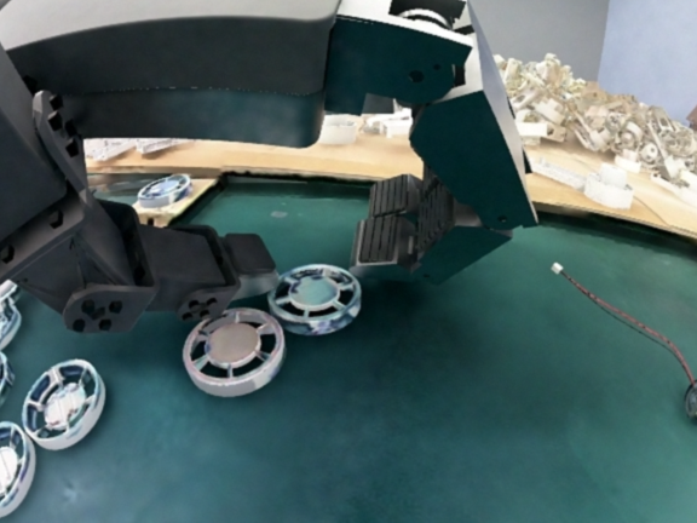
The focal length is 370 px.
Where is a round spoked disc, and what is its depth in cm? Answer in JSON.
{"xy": [314, 297], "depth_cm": 15.0}
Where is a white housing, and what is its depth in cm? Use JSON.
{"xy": [690, 197], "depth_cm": 29.7}
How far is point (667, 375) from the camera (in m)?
0.129
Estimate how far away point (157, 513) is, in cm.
8.7
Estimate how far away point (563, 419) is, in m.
0.116
